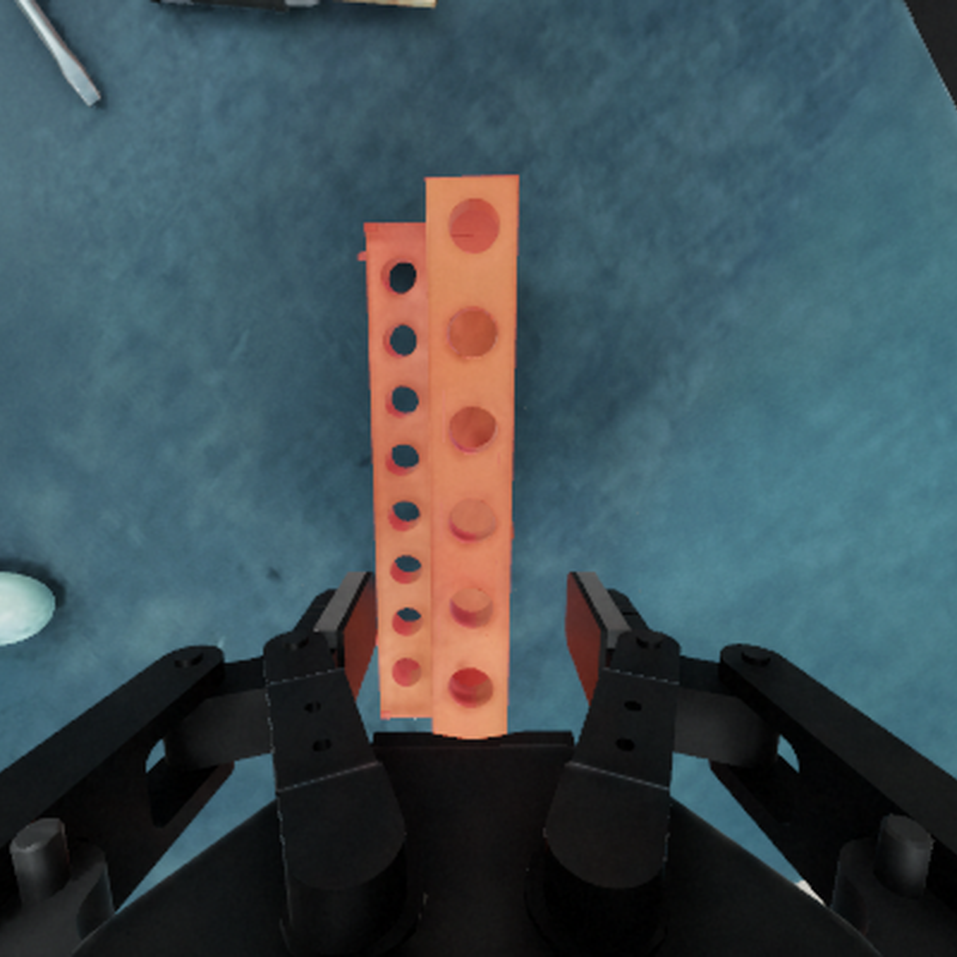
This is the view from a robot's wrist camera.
To have my jaws aim straight at the black handled screwdriver at pixel (51, 37), which way in my camera view: up or down?
Answer:
Up.
Lateral offset direction of the black handled screwdriver at pixel (51, 37) relative to the TCP: left or right?
Answer:
Left.
Which way, and how far, should the hand shift sideways to be centered on the spot at (391, 1)?
Answer:
Left: 1 inch.
Determine the left-right offset of the spot at (888, 127) from the fingertips.
Answer:
Right: 7 inches.
what depth is the spot at (888, 127) at
Answer:
9 inches.
With 2.1 inches more along my pointing direction, would I still be short of the black handled screwdriver at pixel (51, 37)?
Answer:
Yes.
Please state the horizontal and vertical adjustment that aligns the gripper's axis with the spot at (565, 171).
Answer:
Right: 2 inches; up: 6 inches.
